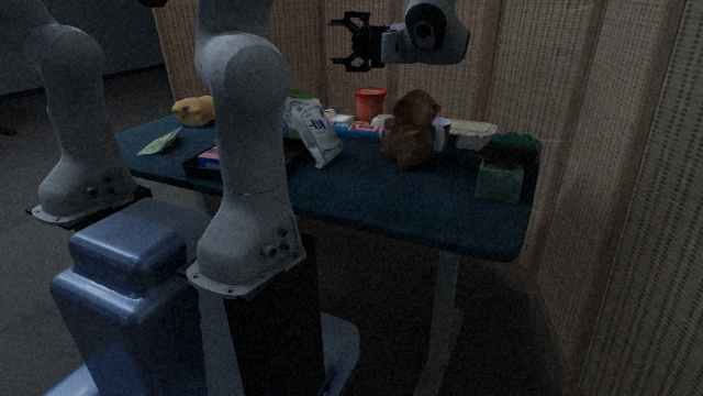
Q1. In this photo, does the yellow toy near column 198, row 112 lie less than 0.6 m from the point the shot was taken from? (yes/no)
A1. No.

Q2. In this photo, does the green plastic packet near column 163, row 144 lie less than 0.6 m from the point the shot was taken from? (yes/no)
A2. No.

Q3. In this photo, does the brown capybara plush near column 415, row 133 lie less than 2 m from the point the shot was taken from? (yes/no)
A3. Yes.

Q4. In this photo, does point column 279, row 63 lie less than 0.4 m from the point the shot was taken from? (yes/no)
A4. No.

Q5. In this photo, does point column 229, row 59 lie less than 0.24 m from the point the shot was taken from? (yes/no)
A5. No.

Q6. In this photo, does point column 187, row 306 lie less than 0.6 m from the point the shot was taken from? (yes/no)
A6. No.

Q7. Camera-to-point column 230, row 218 range? No need to be exact.
A7. 0.67 m.

